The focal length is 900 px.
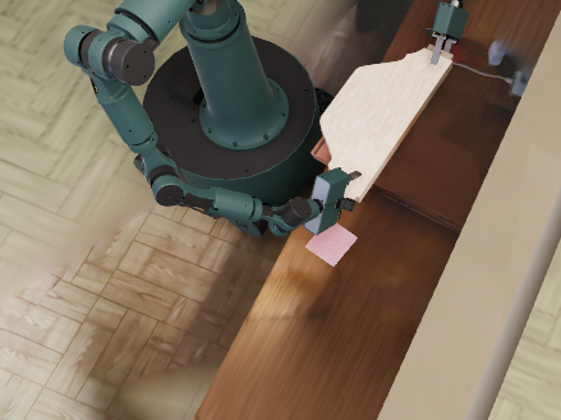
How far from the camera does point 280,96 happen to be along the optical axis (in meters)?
2.594

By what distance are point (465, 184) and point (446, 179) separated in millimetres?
50

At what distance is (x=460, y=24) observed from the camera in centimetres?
238.5

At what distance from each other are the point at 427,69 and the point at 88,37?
1.023 meters

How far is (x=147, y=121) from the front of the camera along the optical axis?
5.975 ft

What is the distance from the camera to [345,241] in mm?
2257

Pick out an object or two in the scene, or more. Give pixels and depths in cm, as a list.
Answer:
- pink square (338,239): 226.3 cm

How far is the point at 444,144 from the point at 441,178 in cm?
10.0

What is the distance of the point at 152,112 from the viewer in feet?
8.691

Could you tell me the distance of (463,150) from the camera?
7.535 feet

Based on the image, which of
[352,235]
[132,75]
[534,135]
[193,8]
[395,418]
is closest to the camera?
[395,418]

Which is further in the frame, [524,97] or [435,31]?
[435,31]

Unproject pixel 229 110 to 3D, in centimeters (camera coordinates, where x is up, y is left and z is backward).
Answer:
(26.0, 13.0, -244.5)

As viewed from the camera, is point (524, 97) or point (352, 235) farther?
point (352, 235)

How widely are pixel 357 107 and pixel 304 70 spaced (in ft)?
1.110

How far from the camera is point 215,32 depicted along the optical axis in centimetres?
219.8

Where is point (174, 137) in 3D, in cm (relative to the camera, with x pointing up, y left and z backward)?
(20.0, 28.8, -260.4)

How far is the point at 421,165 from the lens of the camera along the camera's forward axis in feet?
7.513
